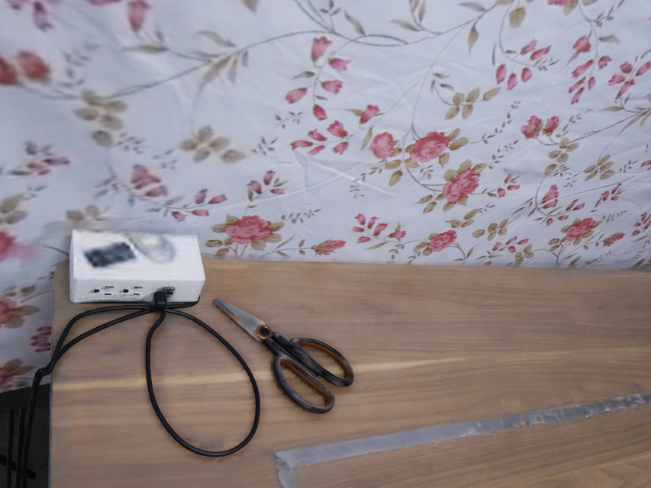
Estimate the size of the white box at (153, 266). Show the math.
Real size ≈ 14.1 cm
Edges: (69, 266), (203, 266)
Size in the image = 203 − 69 = 134 px
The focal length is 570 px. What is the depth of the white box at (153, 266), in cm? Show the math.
Depth = focal length × real size ÷ size in the image = 570 × 14.1 ÷ 134 = 60.0 cm
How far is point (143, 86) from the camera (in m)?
0.524
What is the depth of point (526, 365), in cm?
84.7
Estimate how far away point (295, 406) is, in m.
0.650
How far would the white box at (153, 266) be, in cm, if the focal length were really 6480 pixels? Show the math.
Depth = focal length × real size ÷ size in the image = 6480 × 14.1 ÷ 134 = 681.9 cm
